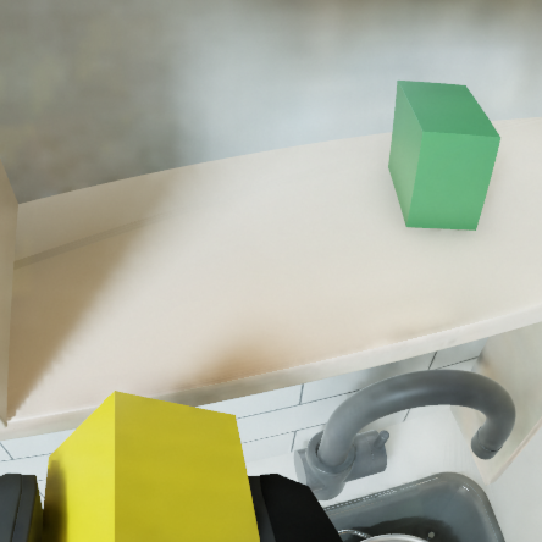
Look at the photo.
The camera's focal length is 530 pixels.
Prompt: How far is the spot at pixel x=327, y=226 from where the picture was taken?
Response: That's 18.1 centimeters.

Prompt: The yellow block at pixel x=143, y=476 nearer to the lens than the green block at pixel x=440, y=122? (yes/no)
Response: Yes.

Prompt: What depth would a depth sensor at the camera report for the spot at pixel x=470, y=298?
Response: 15.9 centimeters from the camera.

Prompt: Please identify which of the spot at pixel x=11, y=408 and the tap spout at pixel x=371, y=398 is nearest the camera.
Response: The spot at pixel x=11, y=408 is closer to the camera.

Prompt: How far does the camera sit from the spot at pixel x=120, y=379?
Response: 13.6 centimeters from the camera.

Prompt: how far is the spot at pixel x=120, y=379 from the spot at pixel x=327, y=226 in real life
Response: ~8.7 centimeters

